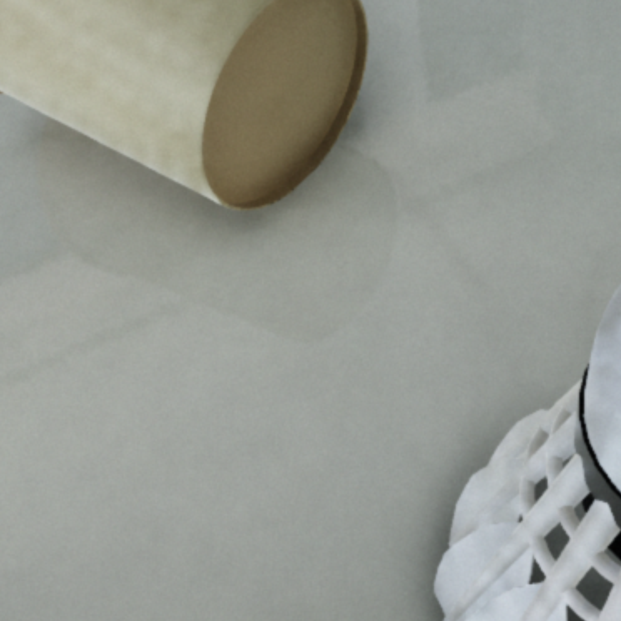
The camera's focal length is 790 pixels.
Q1. Estimate how far from the lens point (616, 483) is. I need it in inches.
A1. 2.8 inches

Q2. How far apart are point (616, 483) and point (286, 22) in real space, point to point in inches?
A2. 4.6 inches

Q3. camera distance: point (274, 186) less than point (212, 146)?
A3. No

Q4. what is distance of point (5, 40) to the camera
I need it in inches.
A4. 6.6 inches

Q5. Point (326, 75) — depth in inches?
A5. 7.0 inches

Q6. In three-dimensional space, how far apart are point (212, 146) and point (274, 186) in inches?
A6. 1.1 inches

Q7. Is point (14, 35) at less than 3 inches from the camera?
A7. No

